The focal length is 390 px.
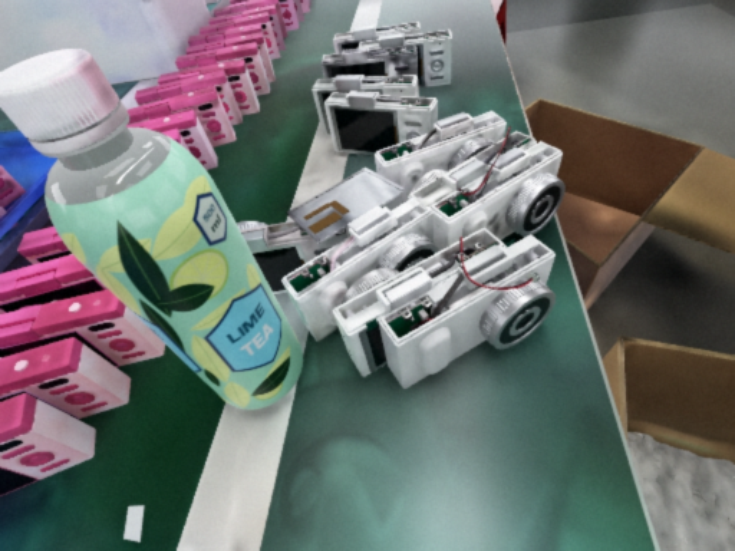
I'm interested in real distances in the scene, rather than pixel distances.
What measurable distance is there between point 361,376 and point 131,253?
6.68 inches

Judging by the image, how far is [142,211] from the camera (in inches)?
5.66

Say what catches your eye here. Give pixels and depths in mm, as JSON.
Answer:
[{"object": "green drink bottle", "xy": [243, 346], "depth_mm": 212}]

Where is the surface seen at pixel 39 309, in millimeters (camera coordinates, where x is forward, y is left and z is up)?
(281, 233, -24)

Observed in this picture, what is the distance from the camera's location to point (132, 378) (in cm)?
31.1

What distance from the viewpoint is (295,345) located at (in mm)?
263

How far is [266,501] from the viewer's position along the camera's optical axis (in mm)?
231

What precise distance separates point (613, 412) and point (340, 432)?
165mm

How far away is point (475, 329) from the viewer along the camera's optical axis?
0.255 metres

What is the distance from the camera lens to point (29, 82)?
0.118 meters

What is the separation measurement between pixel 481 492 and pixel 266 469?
127 mm

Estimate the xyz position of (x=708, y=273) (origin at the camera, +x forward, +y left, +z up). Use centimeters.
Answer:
(113.6, -98.1, 0.6)

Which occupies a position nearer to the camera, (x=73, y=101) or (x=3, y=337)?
(x=73, y=101)

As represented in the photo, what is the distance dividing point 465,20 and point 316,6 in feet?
1.247

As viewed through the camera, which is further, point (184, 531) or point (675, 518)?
point (675, 518)

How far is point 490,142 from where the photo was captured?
1.102 ft

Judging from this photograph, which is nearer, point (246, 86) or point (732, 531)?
point (246, 86)

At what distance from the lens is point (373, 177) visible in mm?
313
